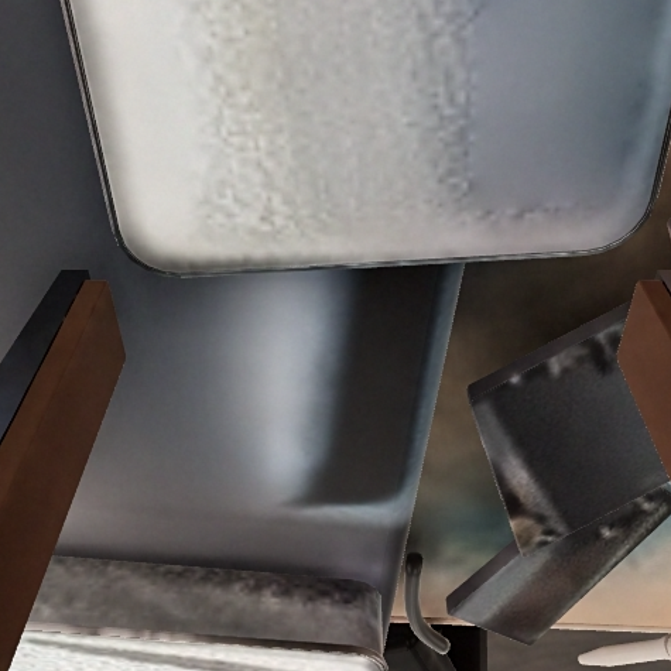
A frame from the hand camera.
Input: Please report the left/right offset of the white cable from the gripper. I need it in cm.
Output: 10 cm right
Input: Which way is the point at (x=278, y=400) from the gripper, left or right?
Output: Left
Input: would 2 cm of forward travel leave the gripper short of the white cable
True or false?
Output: True
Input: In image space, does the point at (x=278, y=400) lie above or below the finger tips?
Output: Below
